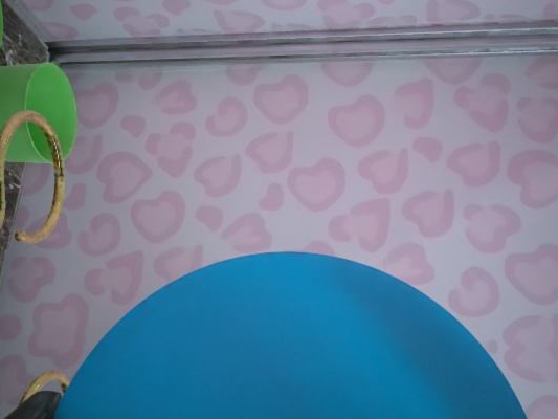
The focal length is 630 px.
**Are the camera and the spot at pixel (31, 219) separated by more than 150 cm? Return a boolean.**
false

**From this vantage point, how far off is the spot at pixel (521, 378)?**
about 68.8 cm

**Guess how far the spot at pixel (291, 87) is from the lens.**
about 83.2 cm

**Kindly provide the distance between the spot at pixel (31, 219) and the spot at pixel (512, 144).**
about 62.1 cm

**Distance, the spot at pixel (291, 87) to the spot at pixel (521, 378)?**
about 44.9 cm

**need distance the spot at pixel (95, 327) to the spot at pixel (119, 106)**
about 30.1 cm

